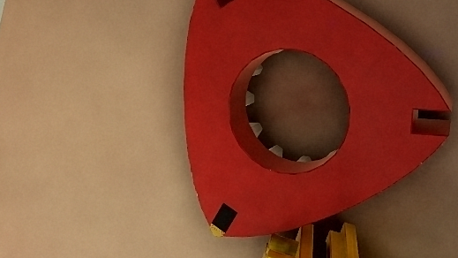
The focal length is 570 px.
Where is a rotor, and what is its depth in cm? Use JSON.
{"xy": [332, 27], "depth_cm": 15.8}
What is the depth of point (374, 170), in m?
0.16
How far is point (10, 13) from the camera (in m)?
0.22
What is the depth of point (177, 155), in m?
0.21
